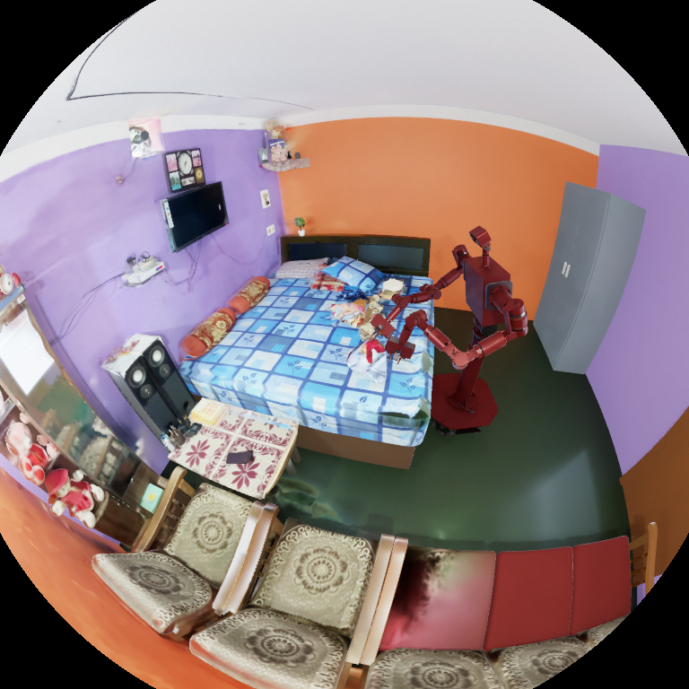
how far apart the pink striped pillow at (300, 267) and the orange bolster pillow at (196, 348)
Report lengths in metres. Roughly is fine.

1.5

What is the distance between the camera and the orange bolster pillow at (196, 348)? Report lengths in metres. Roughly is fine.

1.9

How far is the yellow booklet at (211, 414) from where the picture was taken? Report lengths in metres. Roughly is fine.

1.7

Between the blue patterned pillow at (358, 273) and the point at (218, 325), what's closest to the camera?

point at (218, 325)

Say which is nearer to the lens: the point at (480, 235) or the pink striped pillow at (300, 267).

point at (480, 235)

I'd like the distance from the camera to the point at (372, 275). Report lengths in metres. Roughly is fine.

2.6

